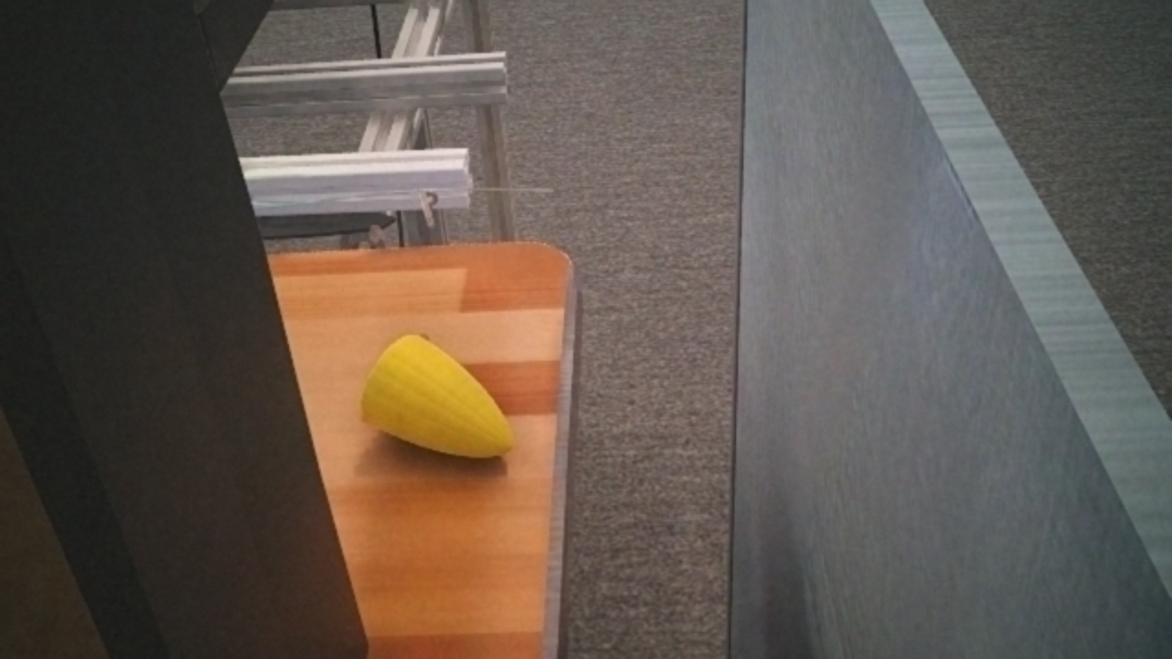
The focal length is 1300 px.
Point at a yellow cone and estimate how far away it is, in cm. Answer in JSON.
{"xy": [423, 394], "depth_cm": 38.5}
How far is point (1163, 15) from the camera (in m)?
1.889
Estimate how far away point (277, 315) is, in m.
0.266
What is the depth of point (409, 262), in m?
0.492
